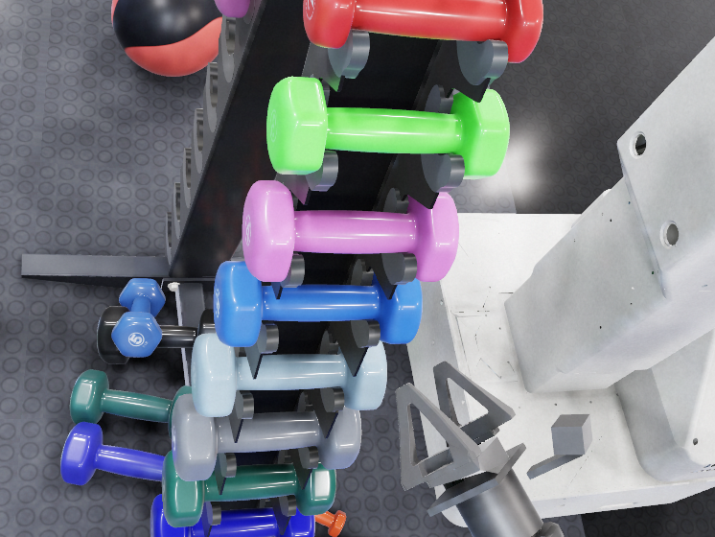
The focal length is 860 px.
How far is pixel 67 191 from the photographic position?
1.58 meters

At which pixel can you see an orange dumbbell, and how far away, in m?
(335, 519), 1.410 m

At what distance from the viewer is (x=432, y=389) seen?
146.4 centimetres

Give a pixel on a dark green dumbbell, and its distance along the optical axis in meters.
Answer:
[92, 394], 1.339 meters

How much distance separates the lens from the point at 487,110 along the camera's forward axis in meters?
0.58

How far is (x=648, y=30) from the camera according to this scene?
2277 mm

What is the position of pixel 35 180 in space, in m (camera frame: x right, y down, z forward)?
(-0.586, -0.160, 1.573)

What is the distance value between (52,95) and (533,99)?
1072 millimetres

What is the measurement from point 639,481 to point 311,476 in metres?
0.62

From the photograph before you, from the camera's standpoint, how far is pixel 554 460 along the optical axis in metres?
0.69

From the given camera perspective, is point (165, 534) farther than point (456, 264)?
No

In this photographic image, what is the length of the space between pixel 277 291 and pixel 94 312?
904mm

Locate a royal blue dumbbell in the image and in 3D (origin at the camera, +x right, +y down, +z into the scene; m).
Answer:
(82, 468), at (-0.411, 0.299, 1.290)

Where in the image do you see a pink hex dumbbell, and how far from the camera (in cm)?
[269,214], 61.1 cm

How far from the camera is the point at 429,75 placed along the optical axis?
63.0cm

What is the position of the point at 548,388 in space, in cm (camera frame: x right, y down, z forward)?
(30.5, 19.2, 137.6)

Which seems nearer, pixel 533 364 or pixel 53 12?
pixel 533 364

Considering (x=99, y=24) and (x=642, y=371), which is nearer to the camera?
(x=642, y=371)

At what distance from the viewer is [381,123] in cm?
56.7

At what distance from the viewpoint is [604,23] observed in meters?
2.24

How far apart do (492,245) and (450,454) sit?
0.86 meters
